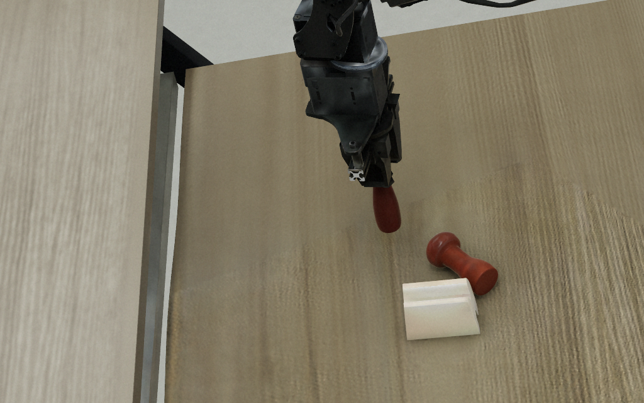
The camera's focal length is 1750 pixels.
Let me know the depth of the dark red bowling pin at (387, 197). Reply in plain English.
The camera is 1.23 m from the dark red bowling pin at (387, 197).
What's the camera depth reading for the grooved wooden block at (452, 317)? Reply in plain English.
Close to 1.23 m.
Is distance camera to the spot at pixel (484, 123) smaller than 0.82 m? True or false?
False.
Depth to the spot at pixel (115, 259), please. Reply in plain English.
1.17 m or so.
